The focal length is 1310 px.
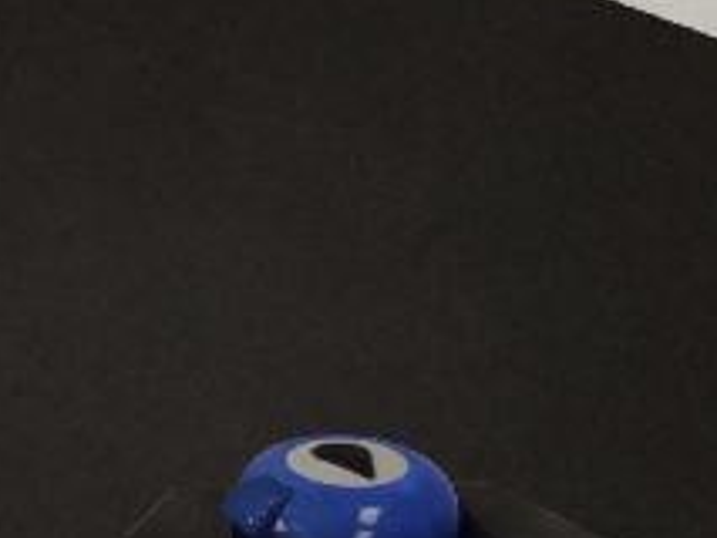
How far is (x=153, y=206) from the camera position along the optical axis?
16.07 inches

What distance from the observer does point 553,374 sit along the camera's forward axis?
1.375ft

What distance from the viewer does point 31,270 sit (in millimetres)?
378

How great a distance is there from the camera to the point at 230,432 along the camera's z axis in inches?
14.48

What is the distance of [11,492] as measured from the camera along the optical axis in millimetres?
334
